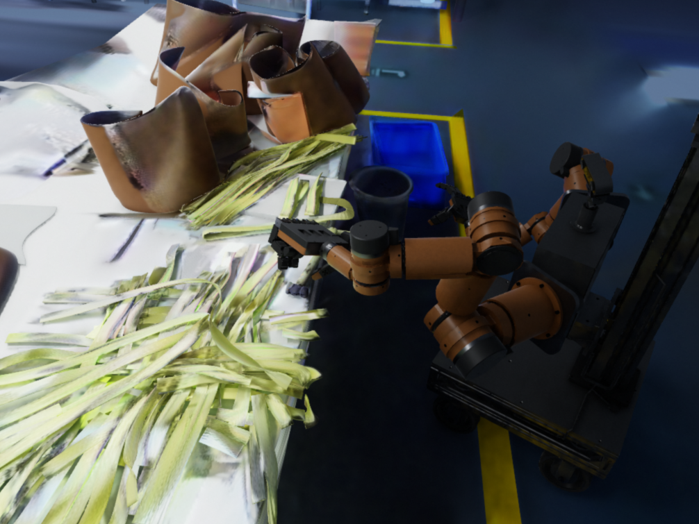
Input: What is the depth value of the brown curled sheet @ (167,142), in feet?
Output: 5.3 ft.
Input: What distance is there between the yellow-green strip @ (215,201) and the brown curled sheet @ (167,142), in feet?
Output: 0.7 ft.
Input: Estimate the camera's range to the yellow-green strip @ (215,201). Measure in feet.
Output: 5.7 ft.
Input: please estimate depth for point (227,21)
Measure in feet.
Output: 7.1 ft.
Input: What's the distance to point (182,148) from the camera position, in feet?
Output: 5.5 ft.
